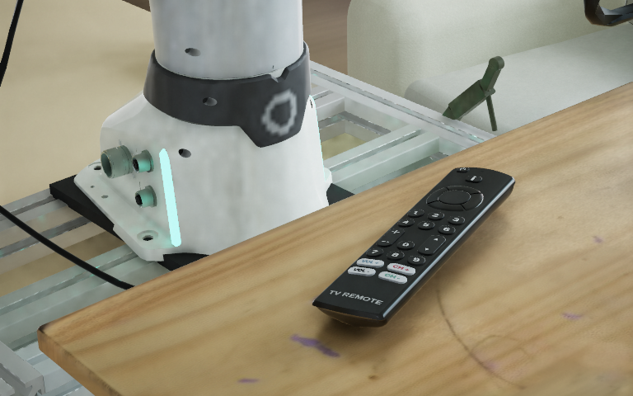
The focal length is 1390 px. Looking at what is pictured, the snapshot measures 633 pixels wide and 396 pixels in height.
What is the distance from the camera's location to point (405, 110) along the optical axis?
4.203ft

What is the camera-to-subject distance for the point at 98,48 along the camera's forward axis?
153.3 centimetres

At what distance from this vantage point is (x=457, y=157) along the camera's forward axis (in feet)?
2.615

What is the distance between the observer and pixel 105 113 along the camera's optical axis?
1.378 metres

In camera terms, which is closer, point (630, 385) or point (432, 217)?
point (630, 385)

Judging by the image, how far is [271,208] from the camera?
1.031 m

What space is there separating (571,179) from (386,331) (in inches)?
7.30

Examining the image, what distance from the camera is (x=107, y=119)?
1113mm

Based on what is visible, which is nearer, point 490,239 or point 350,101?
point 490,239

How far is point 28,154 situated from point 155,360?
717 mm

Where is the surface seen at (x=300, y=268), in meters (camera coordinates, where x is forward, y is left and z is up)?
(0.689, 0.008, -0.035)

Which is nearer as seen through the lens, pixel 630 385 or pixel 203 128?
pixel 630 385

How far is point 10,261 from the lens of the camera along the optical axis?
1108 millimetres

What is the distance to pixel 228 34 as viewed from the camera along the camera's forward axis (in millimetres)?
968

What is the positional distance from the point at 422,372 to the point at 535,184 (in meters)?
0.193

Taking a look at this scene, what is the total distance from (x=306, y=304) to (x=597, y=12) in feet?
0.816

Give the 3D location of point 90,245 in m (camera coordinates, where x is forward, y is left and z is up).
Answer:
(1.145, 0.186, -0.039)
